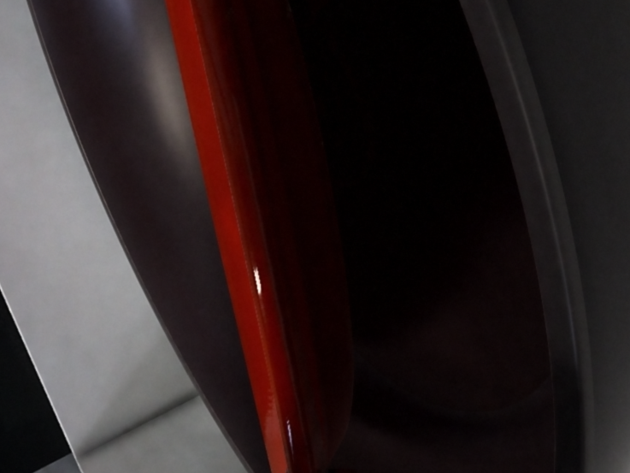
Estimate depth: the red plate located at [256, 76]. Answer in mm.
146 mm

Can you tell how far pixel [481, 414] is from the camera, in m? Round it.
0.25 m

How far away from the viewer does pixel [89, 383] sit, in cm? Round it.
47 cm

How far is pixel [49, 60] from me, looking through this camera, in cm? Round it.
36 cm

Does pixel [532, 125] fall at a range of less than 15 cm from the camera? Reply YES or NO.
YES

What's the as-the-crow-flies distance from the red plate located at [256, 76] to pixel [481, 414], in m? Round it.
0.15 m

